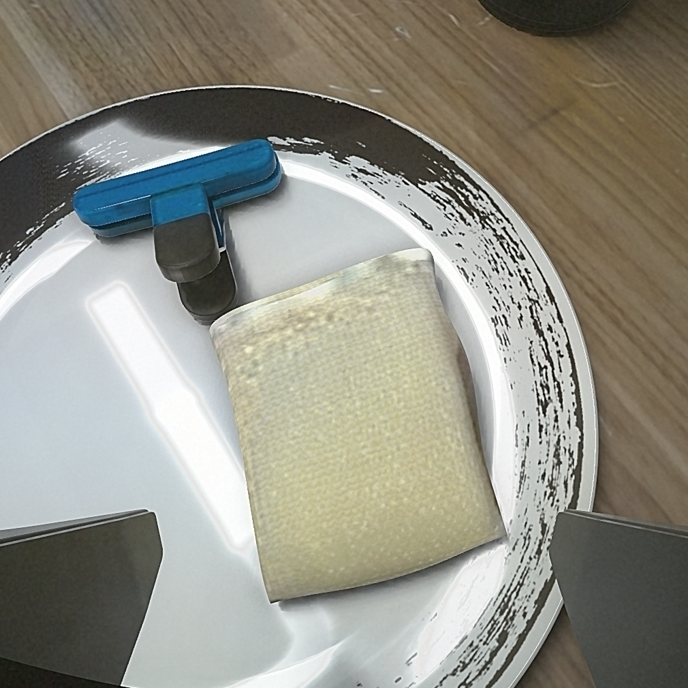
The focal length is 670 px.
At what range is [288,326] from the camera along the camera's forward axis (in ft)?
0.741

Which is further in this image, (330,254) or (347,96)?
(347,96)

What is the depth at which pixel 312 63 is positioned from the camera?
0.299 m

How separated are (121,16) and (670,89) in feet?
0.816

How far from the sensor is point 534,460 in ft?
0.733

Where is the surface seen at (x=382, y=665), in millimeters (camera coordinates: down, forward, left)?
(99, 206, -12)

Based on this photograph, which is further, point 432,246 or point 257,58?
point 257,58

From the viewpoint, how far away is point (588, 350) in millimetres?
247

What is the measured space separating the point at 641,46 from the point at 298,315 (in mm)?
203

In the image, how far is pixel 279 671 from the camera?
0.685 ft

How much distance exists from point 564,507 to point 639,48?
0.688 feet

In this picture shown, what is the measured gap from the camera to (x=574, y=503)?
21.2 cm

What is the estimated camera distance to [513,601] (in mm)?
206

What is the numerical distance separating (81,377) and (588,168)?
216mm

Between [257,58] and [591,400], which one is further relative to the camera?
[257,58]

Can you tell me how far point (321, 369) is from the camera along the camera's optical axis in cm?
21.6

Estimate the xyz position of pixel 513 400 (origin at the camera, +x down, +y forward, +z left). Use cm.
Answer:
(2.0, 23.4, -5.9)
